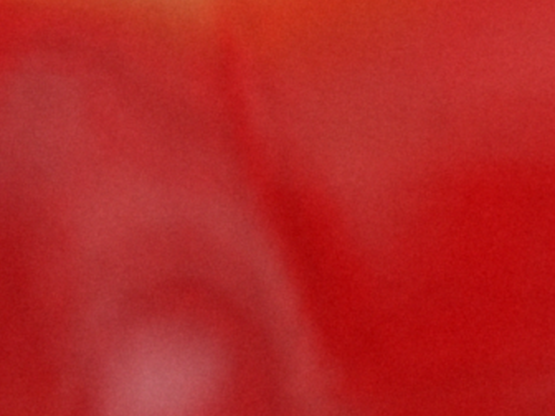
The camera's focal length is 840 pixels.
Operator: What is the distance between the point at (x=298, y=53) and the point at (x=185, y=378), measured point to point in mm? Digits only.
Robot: 9
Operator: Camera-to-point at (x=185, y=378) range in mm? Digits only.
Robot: 20
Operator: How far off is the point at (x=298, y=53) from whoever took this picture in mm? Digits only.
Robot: 23
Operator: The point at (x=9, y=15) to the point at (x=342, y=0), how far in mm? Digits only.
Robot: 9
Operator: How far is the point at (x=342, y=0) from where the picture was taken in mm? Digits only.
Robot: 23
